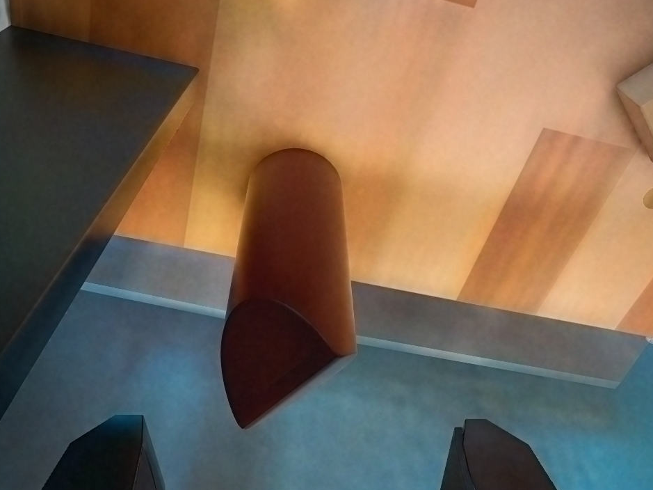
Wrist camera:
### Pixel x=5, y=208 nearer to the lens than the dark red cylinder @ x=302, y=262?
yes

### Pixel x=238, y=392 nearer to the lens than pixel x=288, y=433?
yes

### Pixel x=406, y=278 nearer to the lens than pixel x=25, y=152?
no

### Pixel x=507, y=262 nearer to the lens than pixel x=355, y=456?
yes

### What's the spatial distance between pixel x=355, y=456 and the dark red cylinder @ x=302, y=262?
124mm

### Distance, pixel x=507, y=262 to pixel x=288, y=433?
100mm

